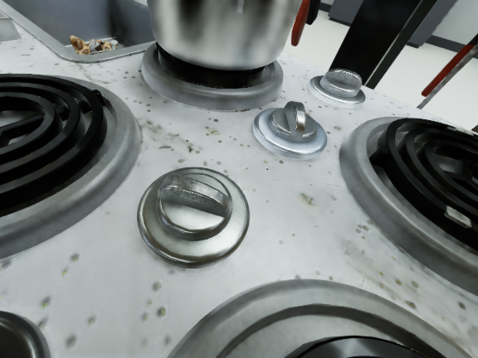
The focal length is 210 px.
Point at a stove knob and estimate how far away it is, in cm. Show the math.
Location: (183, 207)
Edge pixels: (156, 206), (233, 206)
Span in pixels = 233 - 156 = 77 px
True span ~ 3.4 cm
Depth = focal length * true span / span in pixels = 210 * 3.4 / 77 = 9.3 cm
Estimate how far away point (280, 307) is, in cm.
7.2
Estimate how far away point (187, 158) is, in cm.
12.6
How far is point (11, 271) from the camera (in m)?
0.08
